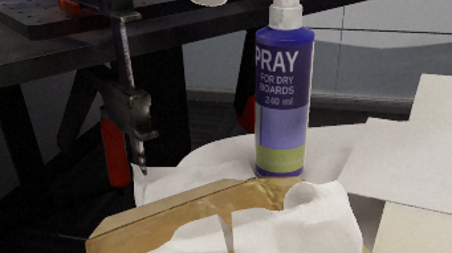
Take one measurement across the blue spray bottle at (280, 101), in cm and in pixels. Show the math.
Physical size ≈ 4.9 cm
Edge pixels: (255, 101), (309, 102)
Size in pixels = √((309 - 255)² + (102 - 101)²) = 54 px
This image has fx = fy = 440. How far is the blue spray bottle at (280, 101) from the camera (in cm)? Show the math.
Depth = focal length × physical size / size in pixels = 440 × 4.9 / 54 = 39.9 cm
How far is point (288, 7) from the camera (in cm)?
35.6
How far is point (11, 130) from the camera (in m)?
1.326
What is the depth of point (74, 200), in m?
1.553
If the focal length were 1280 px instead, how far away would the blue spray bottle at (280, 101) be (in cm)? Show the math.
Depth = focal length × physical size / size in pixels = 1280 × 4.9 / 54 = 116.1 cm
